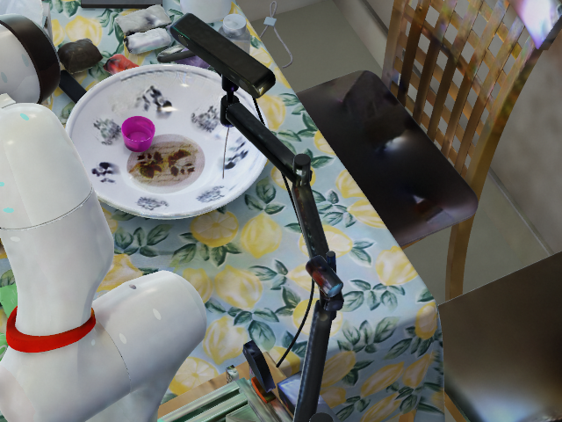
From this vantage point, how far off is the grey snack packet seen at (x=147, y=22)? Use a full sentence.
The grey snack packet seen at (x=147, y=22) lies at roughly 2.49 m from the camera.
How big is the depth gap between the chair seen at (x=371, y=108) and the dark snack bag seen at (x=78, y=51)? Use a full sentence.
The camera's distance to the chair seen at (x=371, y=108) is greater than its distance to the dark snack bag seen at (x=78, y=51) by 0.40 m.
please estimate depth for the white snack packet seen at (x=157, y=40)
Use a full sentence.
In this image, the depth of the white snack packet seen at (x=157, y=40) is roughly 2.46 m.
